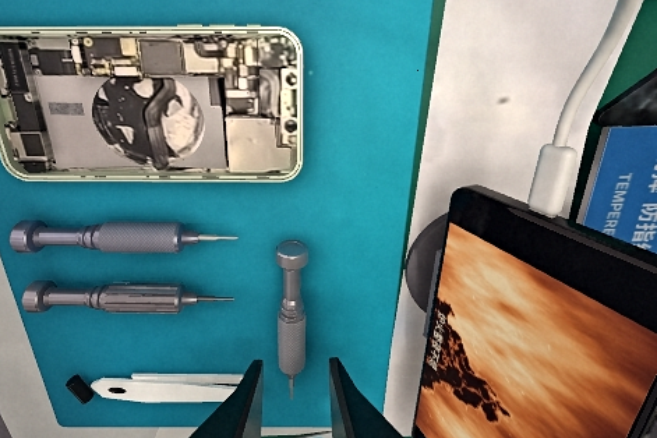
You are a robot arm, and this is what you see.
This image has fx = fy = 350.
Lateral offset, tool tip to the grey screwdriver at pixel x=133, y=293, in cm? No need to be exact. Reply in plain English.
Roughly 9 cm left for the grey screwdriver at pixel x=133, y=293.
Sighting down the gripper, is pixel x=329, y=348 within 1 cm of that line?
Nope.
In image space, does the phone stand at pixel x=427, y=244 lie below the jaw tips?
Nope.
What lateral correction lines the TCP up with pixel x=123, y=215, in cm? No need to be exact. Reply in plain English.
Estimate: 9 cm left.
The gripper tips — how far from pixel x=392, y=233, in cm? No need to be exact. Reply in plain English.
9 cm in a straight line.
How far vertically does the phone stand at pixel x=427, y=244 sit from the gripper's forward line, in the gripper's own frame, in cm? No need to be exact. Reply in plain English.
About 7 cm up.
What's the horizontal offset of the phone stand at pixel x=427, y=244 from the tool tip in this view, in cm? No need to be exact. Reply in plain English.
7 cm right or so.
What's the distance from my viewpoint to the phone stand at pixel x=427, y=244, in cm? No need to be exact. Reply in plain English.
About 18 cm.
